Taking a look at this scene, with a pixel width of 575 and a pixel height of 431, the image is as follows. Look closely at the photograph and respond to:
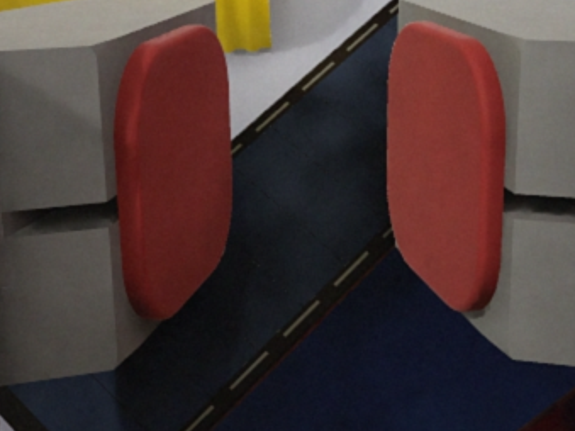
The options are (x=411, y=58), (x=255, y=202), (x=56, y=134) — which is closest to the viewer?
(x=56, y=134)

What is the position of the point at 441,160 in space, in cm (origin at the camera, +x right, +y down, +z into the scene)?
(1.7, -0.6, 11.7)

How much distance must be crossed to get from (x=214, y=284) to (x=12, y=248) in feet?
0.16

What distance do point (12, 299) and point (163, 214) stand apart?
1.8 centimetres

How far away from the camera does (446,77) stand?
0.372 feet

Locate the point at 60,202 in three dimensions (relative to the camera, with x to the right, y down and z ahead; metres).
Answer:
(-0.022, -0.001, 0.104)

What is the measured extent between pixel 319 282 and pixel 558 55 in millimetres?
59

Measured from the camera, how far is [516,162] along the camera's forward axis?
104 mm

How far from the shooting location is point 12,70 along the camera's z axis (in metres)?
0.10

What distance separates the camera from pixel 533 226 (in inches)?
4.17

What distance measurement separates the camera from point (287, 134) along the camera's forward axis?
0.524 feet

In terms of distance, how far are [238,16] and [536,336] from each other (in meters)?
0.08

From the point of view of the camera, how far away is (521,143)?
0.340 feet

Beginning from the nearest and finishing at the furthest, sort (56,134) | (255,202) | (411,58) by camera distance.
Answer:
(56,134), (411,58), (255,202)

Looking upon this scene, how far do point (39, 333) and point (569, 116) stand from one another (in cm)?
5.7

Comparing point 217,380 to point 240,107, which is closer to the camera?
point 217,380

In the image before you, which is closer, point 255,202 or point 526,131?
point 526,131

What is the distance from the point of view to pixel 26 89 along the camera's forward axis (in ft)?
0.33

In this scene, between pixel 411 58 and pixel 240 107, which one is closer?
pixel 411 58

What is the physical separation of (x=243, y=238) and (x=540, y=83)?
6.2cm

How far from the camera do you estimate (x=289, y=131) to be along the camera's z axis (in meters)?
0.16

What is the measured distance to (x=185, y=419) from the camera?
0.463 feet

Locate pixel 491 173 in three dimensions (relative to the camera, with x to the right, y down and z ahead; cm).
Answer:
(2.1, -0.4, 10.7)
